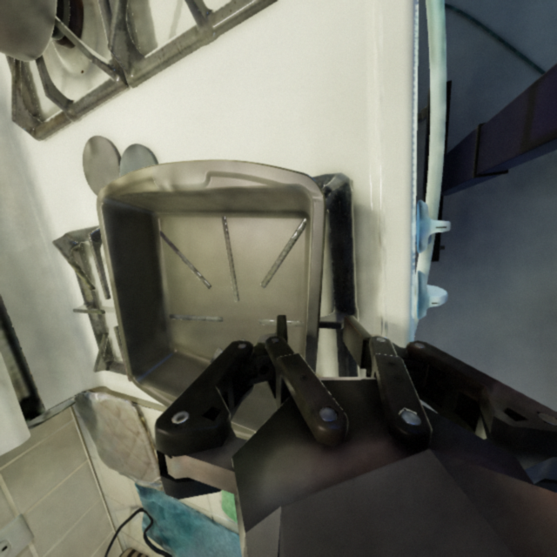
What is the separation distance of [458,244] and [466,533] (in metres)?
1.154

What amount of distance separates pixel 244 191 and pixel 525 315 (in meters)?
1.284

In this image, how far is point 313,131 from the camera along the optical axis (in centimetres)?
18.4

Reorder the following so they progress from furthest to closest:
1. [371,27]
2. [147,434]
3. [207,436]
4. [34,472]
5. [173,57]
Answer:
[34,472] → [147,434] → [173,57] → [371,27] → [207,436]

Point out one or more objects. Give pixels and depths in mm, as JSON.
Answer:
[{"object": "stove knob", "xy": [426, 228], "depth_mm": 203}, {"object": "burner grate", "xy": [123, 43], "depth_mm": 213}, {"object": "pale curved strip", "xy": [439, 84], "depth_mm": 258}, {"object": "burner cap", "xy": [104, 151], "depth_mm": 276}, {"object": "grey baking pan", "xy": [229, 191], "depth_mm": 149}]

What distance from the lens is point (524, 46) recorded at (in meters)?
0.712

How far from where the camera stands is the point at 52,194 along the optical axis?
0.353 m

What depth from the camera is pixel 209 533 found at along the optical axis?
374 mm

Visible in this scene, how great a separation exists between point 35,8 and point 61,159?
0.550 feet

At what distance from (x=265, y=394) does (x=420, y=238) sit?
0.730 ft

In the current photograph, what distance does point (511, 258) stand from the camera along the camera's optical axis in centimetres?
84.2

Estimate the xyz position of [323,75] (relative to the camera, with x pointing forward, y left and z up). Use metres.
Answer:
(0.172, -0.037, 0.167)

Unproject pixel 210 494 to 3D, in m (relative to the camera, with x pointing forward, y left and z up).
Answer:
(0.354, 0.115, -0.365)

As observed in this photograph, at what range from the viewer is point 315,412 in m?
0.067

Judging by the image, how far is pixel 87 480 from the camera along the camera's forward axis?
1.604 feet

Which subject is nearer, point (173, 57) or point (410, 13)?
point (410, 13)

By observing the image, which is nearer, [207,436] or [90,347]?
[207,436]

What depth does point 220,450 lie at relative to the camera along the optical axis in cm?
6.8
